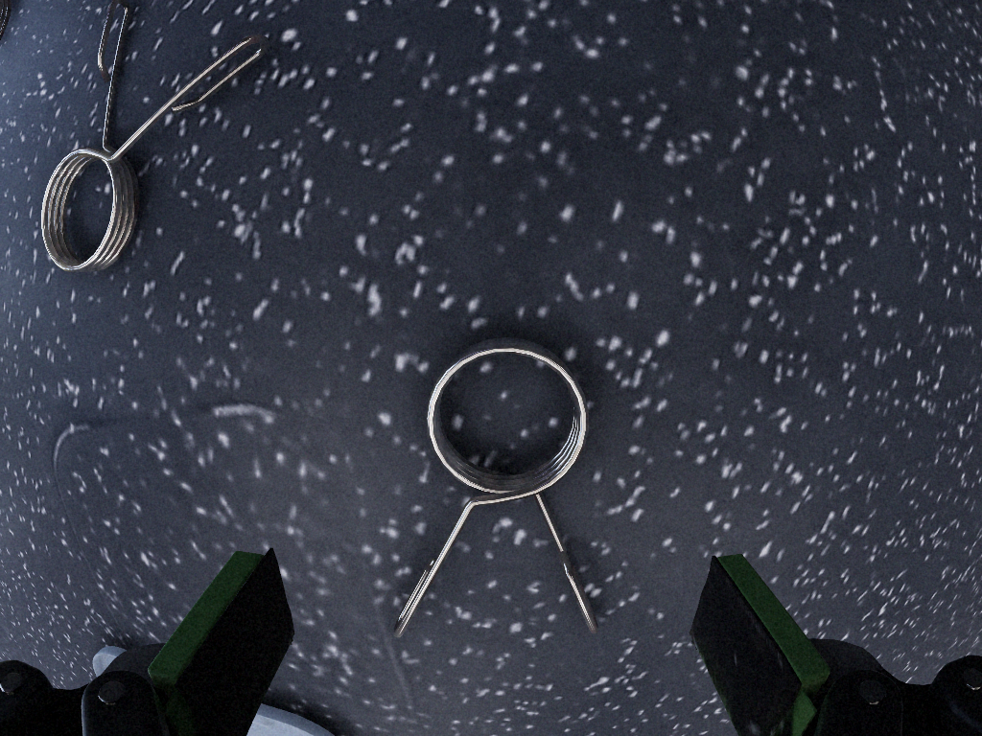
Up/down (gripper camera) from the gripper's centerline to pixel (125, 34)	Up
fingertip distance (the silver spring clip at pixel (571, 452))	8 centimeters
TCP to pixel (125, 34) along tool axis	9 centimeters
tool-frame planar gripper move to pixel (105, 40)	18 centimeters left and 19 centimeters up
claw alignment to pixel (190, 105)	12 centimeters left and 14 centimeters up
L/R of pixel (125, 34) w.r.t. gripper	Left
